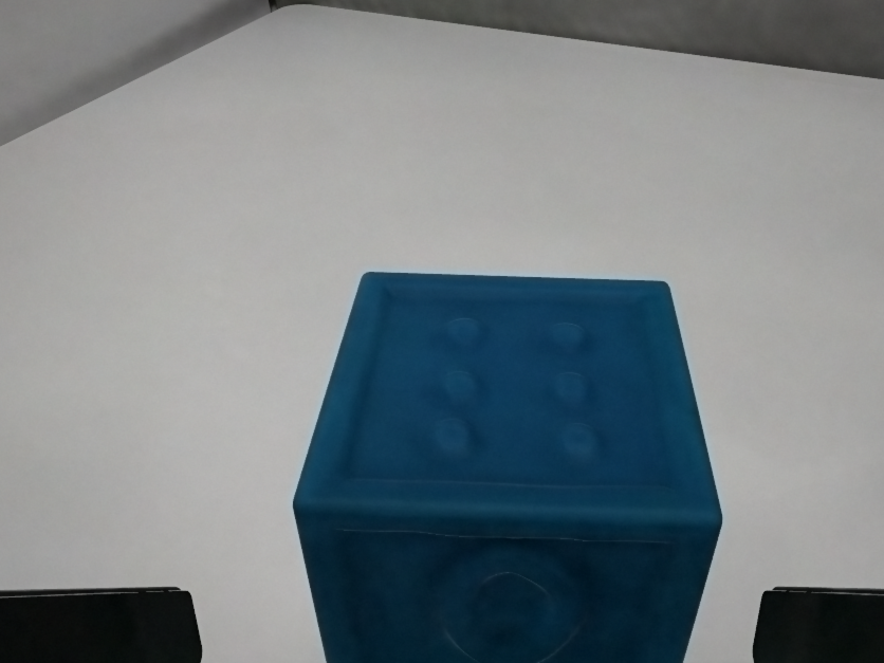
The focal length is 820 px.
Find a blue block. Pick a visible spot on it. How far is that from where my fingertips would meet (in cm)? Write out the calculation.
Where the fingertips would meet: pixel (477, 619), depth ≈ 10.8 cm
Blue block: pixel (574, 503), depth ≈ 10.2 cm
Ahead = object depth - fingertip depth = 10.2 - 10.8 = -0.6 cm
Right of the fingertips ≈ 1.2 cm
Down from the fingertips ≈ -1.6 cm
Straight-line distance = √(ahead² + right² + down²) = √((-0.6)² + 1.2² + (-1.6)²) = 2.1 cm
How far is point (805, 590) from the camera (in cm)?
9.4
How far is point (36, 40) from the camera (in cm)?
68.9
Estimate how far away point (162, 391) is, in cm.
43.8
